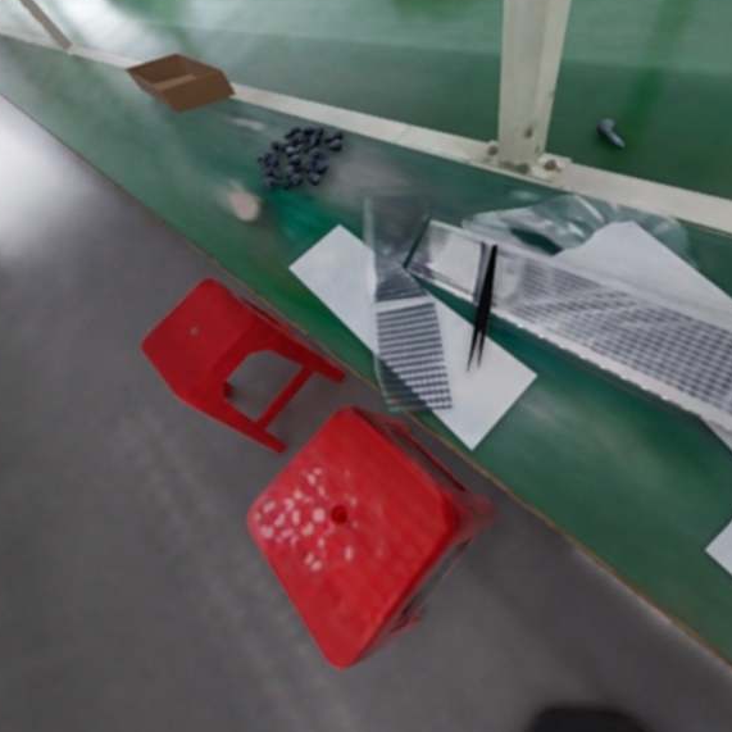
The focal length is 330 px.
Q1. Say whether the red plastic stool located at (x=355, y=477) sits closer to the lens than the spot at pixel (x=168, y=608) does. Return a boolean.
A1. True

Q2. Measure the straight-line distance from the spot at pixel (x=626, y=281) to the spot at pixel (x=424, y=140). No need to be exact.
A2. About 32 centimeters apart.

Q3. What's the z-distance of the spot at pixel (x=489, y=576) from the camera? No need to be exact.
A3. Somewhere near 92 centimeters.

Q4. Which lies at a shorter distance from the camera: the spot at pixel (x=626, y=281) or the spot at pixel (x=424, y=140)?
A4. the spot at pixel (x=626, y=281)

